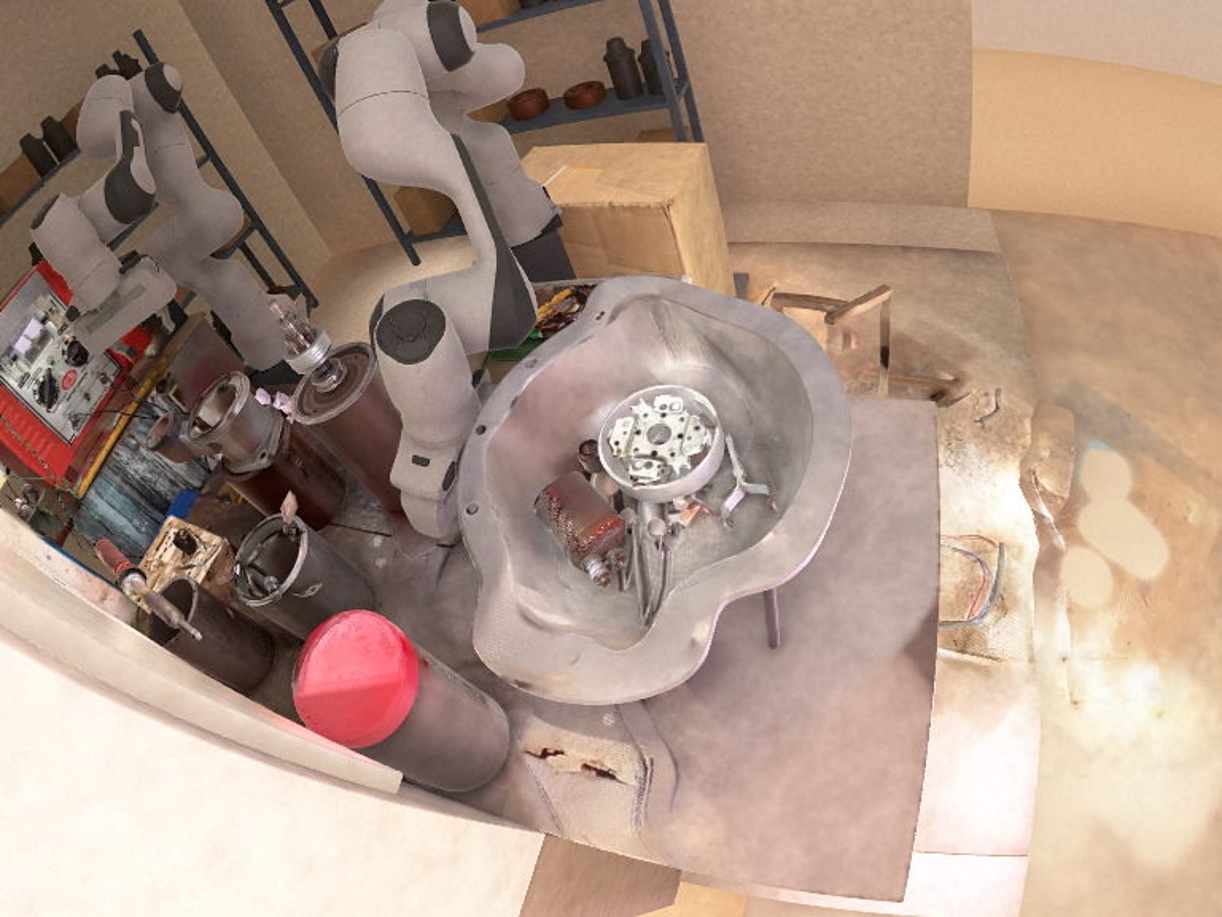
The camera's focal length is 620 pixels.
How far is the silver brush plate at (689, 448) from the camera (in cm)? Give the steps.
Real size: about 8.8 cm
Opposite edges: (618, 458), (699, 417)
Size in pixels = sqrt((699 - 618)^2 + (458 - 417)^2) = 91 px
Distance from the camera = focal length * real size / size in pixels = 620 * 8.8 / 91 = 60.0 cm
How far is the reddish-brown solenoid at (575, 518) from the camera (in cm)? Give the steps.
Real size: about 10.5 cm
Opposite edges: (545, 485), (622, 568)
Size in pixels = sqrt((622 - 545)^2 + (568 - 485)^2) = 113 px
Distance from the camera = focal length * real size / size in pixels = 620 * 10.5 / 113 = 57.6 cm
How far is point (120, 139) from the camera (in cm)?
68.1
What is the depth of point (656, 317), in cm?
65.2
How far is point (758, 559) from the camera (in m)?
0.447
